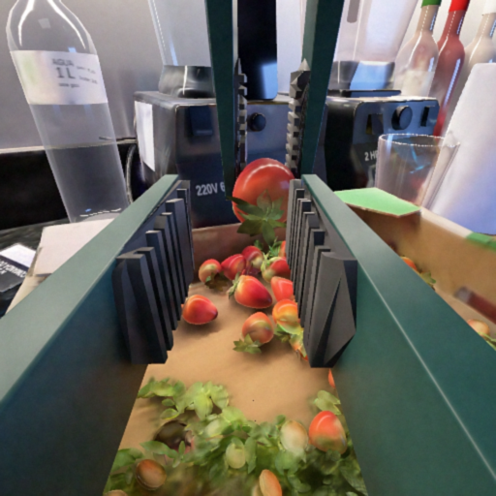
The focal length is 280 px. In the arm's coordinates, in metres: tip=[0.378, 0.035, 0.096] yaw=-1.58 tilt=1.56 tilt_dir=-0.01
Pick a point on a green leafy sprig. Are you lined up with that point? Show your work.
Green leafy sprig: at (200, 392)
Spot straight below the gripper: (242, 442)
Error right in the image ≈ -0.026 m
Error up in the image ≈ 0.026 m
Image right, in the arm's axes = (cos(yaw), sin(yaw)) = (cos(-1.58), sin(-1.58)) = (-0.009, -1.000)
Image up, in the arm's axes = (-sin(yaw), cos(yaw)) = (1.000, -0.009)
Move = error right × image right + error up × image up = -0.026 × (-0.009, -1.000) + 0.026 × (1.000, -0.009) = (0.026, 0.026) m
New position = tip + move = (0.378, 0.035) + (0.026, 0.026) = (0.404, 0.061) m
Distance to move = √(0.026² + 0.026²) = 0.037 m
Lined up (within 0.02 m)? 0.037 ≥ 0.02, so no
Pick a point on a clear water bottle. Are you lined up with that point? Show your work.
Clear water bottle: at (46, 81)
Spot straight below the gripper: (242, 442)
Error right in the image ≈ -0.204 m
Error up in the image ≈ 0.260 m
Image right, in the arm's axes = (cos(yaw), sin(yaw)) = (cos(-1.58), sin(-1.58)) = (-0.009, -1.000)
Image up, in the arm's axes = (-sin(yaw), cos(yaw)) = (1.000, -0.009)
Move = error right × image right + error up × image up = -0.204 × (-0.009, -1.000) + 0.260 × (1.000, -0.009) = (0.262, 0.202) m
New position = tip + move = (0.378, 0.035) + (0.262, 0.202) = (0.640, 0.237) m
Distance to move = √(0.262² + 0.202²) = 0.331 m
Lined up (within 0.02 m)? 0.331 ≥ 0.02, so no
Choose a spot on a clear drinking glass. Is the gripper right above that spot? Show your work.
Clear drinking glass: at (406, 162)
Spot straight below the gripper: (242, 442)
Error right in the image ≈ 0.167 m
Error up in the image ≈ 0.216 m
Image right, in the arm's axes = (cos(yaw), sin(yaw)) = (cos(-1.58), sin(-1.58)) = (-0.009, -1.000)
Image up, in the arm's axes = (-sin(yaw), cos(yaw)) = (1.000, -0.009)
Move = error right × image right + error up × image up = 0.167 × (-0.009, -1.000) + 0.216 × (1.000, -0.009) = (0.214, -0.169) m
New position = tip + move = (0.378, 0.035) + (0.214, -0.169) = (0.592, -0.134) m
Distance to move = √(0.214² + (-0.169)²) = 0.273 m
Lined up (within 0.02 m)? 0.273 ≥ 0.02, so no
